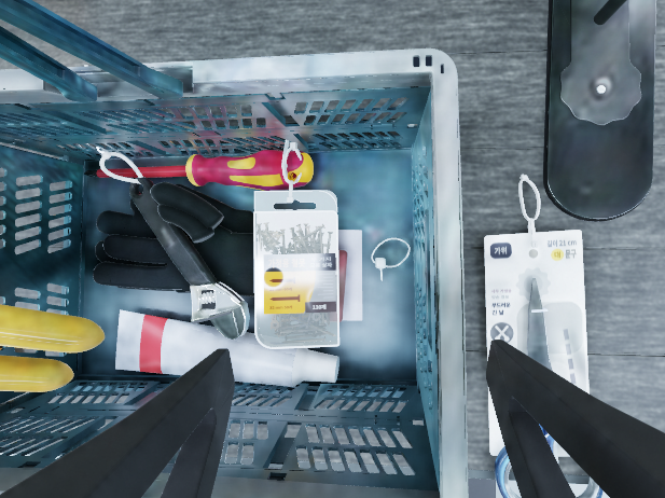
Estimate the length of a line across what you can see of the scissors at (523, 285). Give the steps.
Actual size ≈ 7.4 cm
Edges: (485, 287), (584, 282)
Size in pixels = sqrt((584 - 485)^2 + (287 - 282)^2) = 99 px
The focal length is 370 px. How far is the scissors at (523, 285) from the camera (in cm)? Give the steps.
Distance from the camera = focal length * actual size / size in pixels = 370 * 7.4 / 99 = 27.7 cm
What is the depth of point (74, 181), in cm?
31.0
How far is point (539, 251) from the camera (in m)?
0.285
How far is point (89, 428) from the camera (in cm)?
22.8
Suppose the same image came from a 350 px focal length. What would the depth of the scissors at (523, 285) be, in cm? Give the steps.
Distance from the camera = focal length * actual size / size in pixels = 350 * 7.4 / 99 = 26.2 cm
